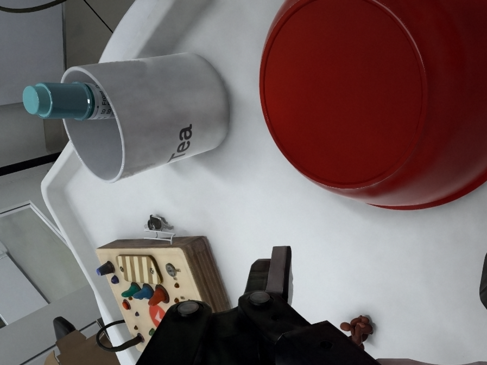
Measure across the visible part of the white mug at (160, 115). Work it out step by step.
Real span ≈ 12.5 cm
Edges: (65, 128), (229, 107)
Span in the image = √((229 − 65)² + (128 − 107)²) = 165 px
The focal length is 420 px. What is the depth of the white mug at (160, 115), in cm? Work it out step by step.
Depth = focal length × real span ÷ span in the image = 420 × 12.5 ÷ 165 = 31.8 cm
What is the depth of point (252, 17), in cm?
29.3
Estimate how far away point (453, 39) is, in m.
0.178
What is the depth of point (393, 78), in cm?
18.9
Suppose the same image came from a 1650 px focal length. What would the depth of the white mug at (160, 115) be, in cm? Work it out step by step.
Depth = focal length × real span ÷ span in the image = 1650 × 12.5 ÷ 165 = 125.0 cm
